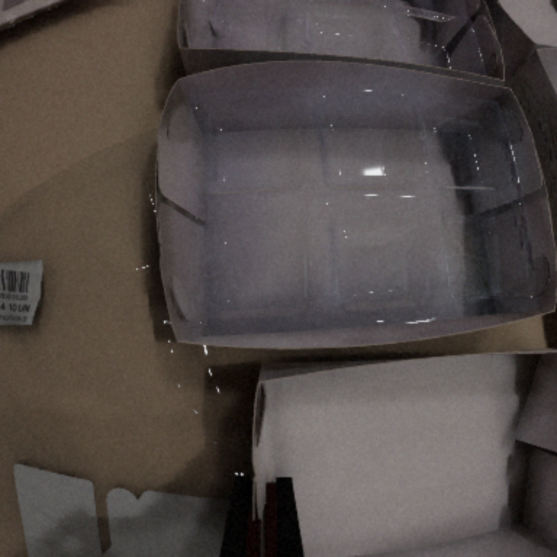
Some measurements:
To grasp the rectangular tray seen at (446, 225), the jaws have to slide right.
The forward distance from the fingertips along the tool axis to the rectangular tray seen at (446, 225) is 2 in.
